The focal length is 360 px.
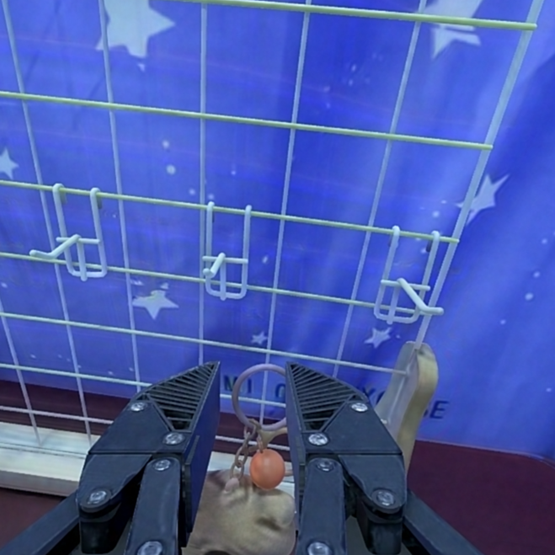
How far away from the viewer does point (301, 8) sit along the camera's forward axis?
16.8cm

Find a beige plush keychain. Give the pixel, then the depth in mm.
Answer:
(264, 533), 149 mm

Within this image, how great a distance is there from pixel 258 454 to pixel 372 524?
0.093 metres

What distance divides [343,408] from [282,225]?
0.417 ft

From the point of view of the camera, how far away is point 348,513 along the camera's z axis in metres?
0.081

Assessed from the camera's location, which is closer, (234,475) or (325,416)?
(325,416)

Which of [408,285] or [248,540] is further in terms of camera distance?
[408,285]

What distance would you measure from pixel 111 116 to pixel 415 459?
429 mm

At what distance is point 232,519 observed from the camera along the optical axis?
144mm

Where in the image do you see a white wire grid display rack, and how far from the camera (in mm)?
(62, 463), 313 mm

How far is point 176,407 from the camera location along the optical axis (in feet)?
0.370

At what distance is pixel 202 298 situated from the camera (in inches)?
9.63

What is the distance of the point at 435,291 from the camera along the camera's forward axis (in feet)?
0.739

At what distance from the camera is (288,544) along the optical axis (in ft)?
0.519

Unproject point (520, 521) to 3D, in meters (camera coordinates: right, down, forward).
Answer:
(0.232, 0.234, 0.354)

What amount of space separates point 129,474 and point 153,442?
0.041 ft

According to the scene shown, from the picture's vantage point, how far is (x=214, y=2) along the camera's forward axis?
0.555 feet

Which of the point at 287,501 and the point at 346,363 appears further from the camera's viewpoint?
the point at 346,363

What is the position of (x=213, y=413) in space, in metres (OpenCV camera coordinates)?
(-0.024, 0.052, 0.135)
